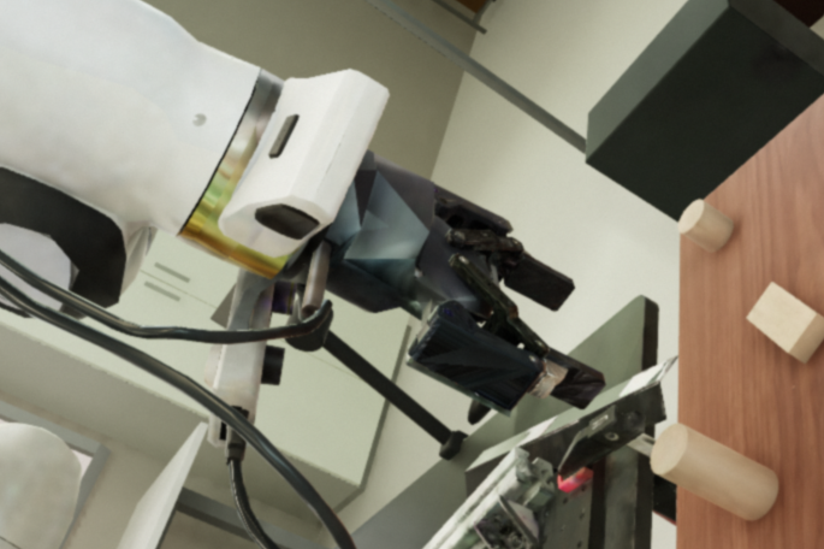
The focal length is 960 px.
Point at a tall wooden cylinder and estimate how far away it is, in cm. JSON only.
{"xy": [713, 459], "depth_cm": 52.2}
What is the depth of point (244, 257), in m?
0.43
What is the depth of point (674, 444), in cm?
52.9
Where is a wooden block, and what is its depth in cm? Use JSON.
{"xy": [798, 323], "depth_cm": 56.2}
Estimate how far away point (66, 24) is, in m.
0.38
